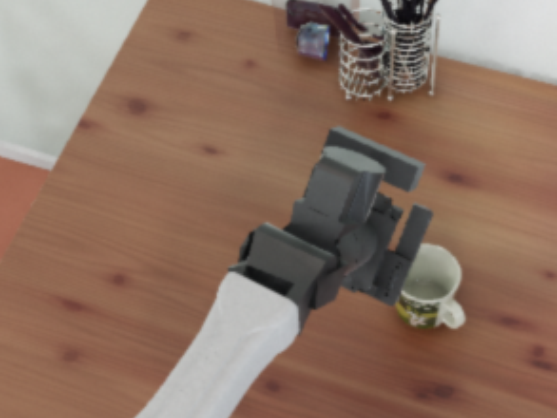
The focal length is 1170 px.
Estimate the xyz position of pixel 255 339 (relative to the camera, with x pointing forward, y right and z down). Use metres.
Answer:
(0.912, -0.018, 0.102)

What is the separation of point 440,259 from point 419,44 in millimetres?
309

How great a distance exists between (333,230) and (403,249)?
0.507 feet

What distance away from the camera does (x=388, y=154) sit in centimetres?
105.3

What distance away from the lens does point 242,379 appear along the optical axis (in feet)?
3.00

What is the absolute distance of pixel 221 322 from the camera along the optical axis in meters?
0.92

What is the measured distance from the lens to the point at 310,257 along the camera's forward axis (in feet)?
3.12

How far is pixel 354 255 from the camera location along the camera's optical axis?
3.426 ft

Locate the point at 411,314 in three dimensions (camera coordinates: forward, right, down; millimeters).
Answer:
(1392, 159, 126)

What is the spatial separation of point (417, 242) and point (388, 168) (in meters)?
0.10

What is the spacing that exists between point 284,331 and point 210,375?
0.244 feet

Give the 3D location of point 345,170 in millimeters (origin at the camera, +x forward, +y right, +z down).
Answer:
(980, 56, -33)

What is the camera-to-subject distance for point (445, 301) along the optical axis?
1.36m

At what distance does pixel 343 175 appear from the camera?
978mm

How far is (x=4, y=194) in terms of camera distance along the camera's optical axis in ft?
6.33

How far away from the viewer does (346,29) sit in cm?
149.4

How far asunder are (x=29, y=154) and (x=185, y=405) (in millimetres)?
1586
